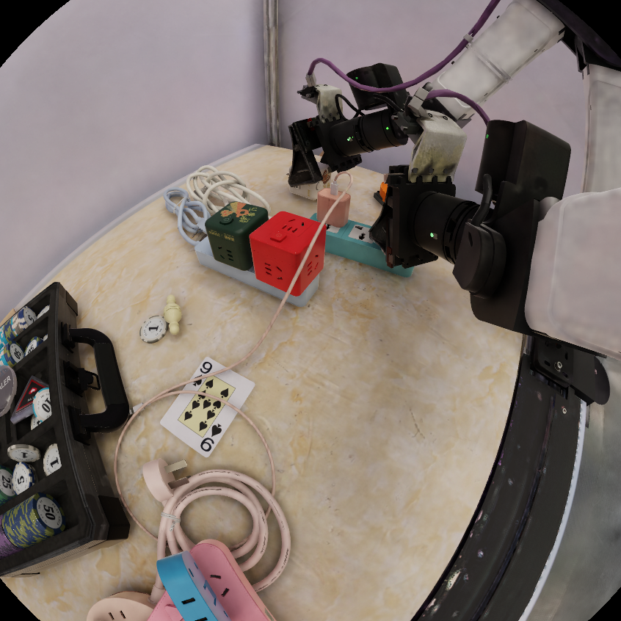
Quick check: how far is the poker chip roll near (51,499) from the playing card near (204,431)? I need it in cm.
17.5 cm.
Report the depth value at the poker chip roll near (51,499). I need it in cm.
12.8 cm.
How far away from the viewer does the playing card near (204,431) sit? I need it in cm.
22.8 cm.
